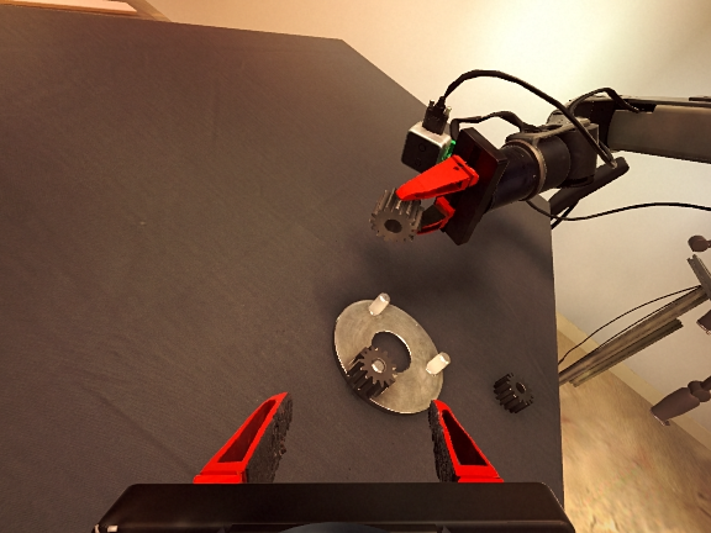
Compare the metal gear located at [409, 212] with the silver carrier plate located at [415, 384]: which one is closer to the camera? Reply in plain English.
Should be the metal gear.
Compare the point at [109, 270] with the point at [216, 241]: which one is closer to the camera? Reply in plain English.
Should be the point at [109, 270].
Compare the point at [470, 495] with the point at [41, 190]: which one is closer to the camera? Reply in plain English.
Should be the point at [470, 495].
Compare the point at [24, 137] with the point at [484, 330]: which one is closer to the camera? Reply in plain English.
Should be the point at [24, 137].
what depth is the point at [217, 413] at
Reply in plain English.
It's about 287 mm away.
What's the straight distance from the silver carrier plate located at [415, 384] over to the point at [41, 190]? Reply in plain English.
They're about 391 mm apart.
